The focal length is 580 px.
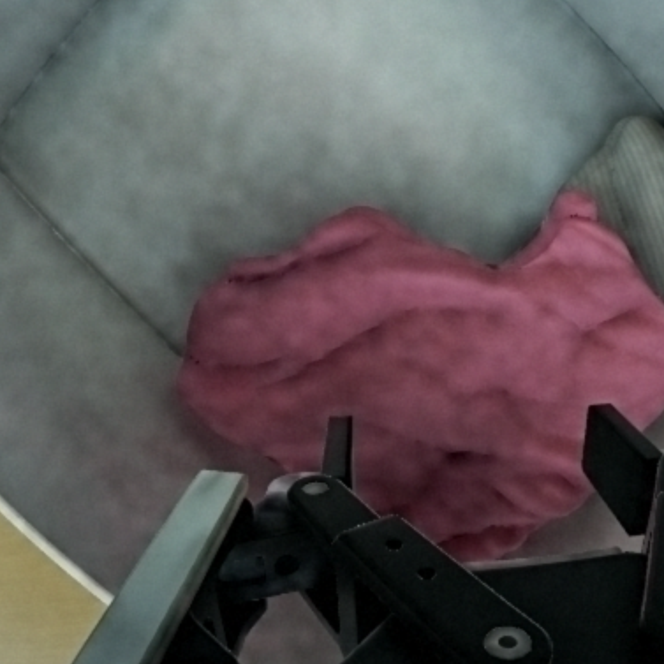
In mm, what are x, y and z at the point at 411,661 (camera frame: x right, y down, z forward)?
(10, 45, 70)

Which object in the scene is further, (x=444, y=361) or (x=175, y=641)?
(x=444, y=361)

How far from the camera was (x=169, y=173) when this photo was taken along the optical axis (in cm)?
27.8

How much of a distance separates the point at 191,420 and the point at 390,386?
0.306 ft

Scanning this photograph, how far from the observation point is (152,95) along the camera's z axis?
0.270 meters

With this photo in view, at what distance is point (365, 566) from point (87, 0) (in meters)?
0.295

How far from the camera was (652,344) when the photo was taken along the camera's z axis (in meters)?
0.228

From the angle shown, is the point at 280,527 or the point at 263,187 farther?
the point at 263,187

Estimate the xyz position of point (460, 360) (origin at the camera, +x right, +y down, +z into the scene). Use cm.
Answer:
(5.2, 1.2, 23.4)

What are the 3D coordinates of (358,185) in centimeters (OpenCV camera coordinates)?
(1.2, -7.0, 27.4)

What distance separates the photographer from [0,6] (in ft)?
0.661

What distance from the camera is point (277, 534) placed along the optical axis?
108mm

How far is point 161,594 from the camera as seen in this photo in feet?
0.254

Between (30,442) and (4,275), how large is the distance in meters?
0.088

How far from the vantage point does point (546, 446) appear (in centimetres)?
23.7

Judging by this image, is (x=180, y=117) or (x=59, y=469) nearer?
(x=59, y=469)

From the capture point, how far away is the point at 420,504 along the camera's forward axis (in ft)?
0.843

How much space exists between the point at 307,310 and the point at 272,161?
8.7cm

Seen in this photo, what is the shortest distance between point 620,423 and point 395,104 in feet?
0.620

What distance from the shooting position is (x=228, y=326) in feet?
0.779

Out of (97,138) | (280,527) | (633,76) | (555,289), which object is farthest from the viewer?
(97,138)

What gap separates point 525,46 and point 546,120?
0.039m

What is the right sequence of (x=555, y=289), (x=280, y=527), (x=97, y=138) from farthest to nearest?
(x=97, y=138) > (x=555, y=289) > (x=280, y=527)
